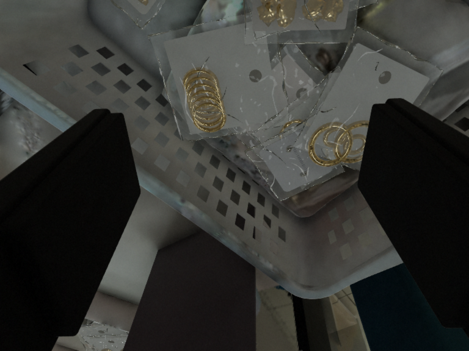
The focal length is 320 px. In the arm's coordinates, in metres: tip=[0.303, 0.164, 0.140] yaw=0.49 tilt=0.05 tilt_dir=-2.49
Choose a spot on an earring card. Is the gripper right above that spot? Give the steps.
Earring card: at (301, 113)
Spot straight below the gripper: (250, 58)
Error right in the image ≈ 0.028 m
Error up in the image ≈ -0.031 m
Image right, in the arm's axes = (cos(yaw), sin(yaw)) = (cos(0.49), sin(0.49)) = (0.882, 0.471)
Image up, in the arm's axes = (-sin(yaw), cos(yaw)) = (-0.471, 0.882)
Move = error right · image right + error up · image up = 0.028 · (0.882, 0.471) + (-0.031) · (-0.471, 0.882) = (0.039, -0.014) m
Goal = tip + move = (0.303, 0.164) + (0.039, -0.014) = (0.342, 0.150) m
Distance to move = √(0.039² + (-0.014)²) = 0.041 m
Lined up (within 0.02 m)? 0.041 ≥ 0.02, so no
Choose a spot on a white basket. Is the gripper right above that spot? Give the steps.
White basket: at (304, 246)
Spot straight below the gripper: (250, 58)
Error right in the image ≈ 0.036 m
Error up in the image ≈ -0.122 m
Image right, in the arm's axes = (cos(yaw), sin(yaw)) = (cos(0.49), sin(0.49)) = (0.882, 0.471)
Image up, in the arm's axes = (-sin(yaw), cos(yaw)) = (-0.471, 0.882)
Move = error right · image right + error up · image up = 0.036 · (0.882, 0.471) + (-0.122) · (-0.471, 0.882) = (0.089, -0.091) m
Goal = tip + move = (0.303, 0.164) + (0.089, -0.091) = (0.392, 0.073) m
Distance to move = √(0.089² + (-0.091)²) = 0.127 m
Lined up (within 0.02 m)? 0.127 ≥ 0.02, so no
